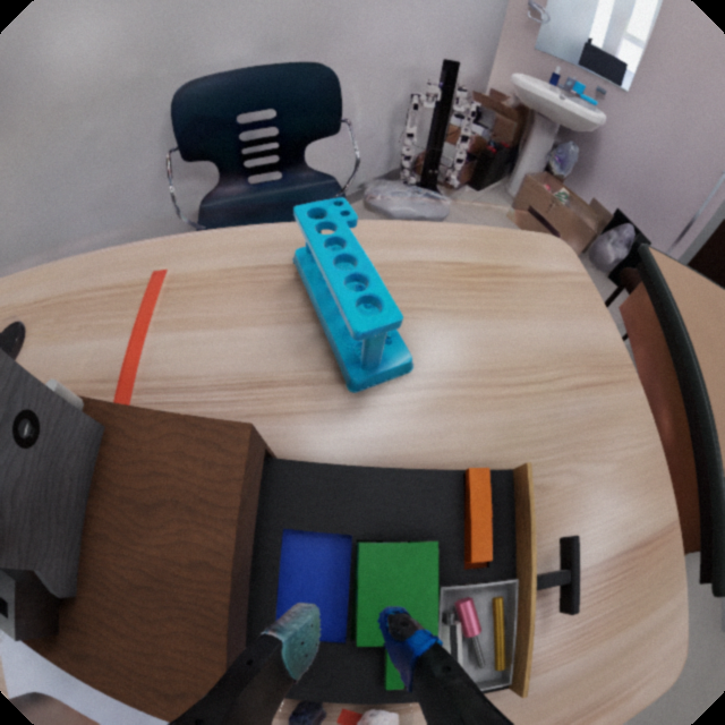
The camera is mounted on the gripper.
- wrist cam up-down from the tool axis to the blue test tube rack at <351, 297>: up: 11 centimeters
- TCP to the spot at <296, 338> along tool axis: 20 centimeters
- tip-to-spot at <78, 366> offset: left: 29 centimeters, up: 5 centimeters, forward: 17 centimeters
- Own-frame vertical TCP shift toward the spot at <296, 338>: up
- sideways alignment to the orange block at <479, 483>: right: 8 centimeters
